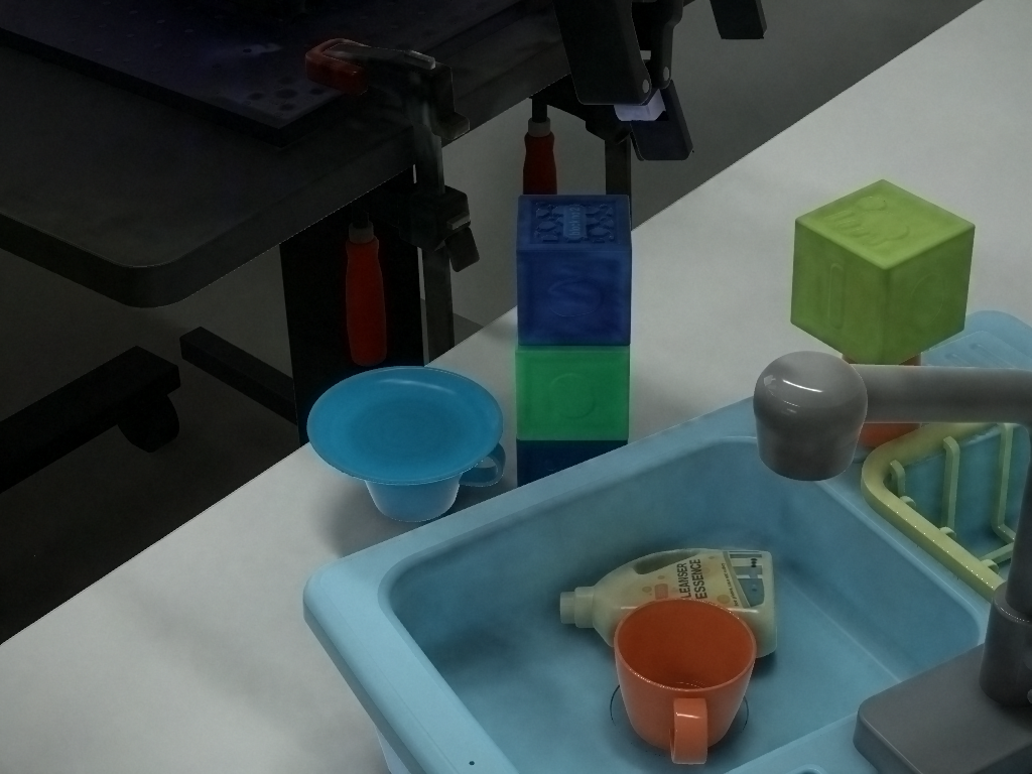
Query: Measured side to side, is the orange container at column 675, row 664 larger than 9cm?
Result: Nope.
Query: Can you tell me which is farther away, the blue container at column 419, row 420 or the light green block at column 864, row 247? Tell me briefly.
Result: It's the blue container.
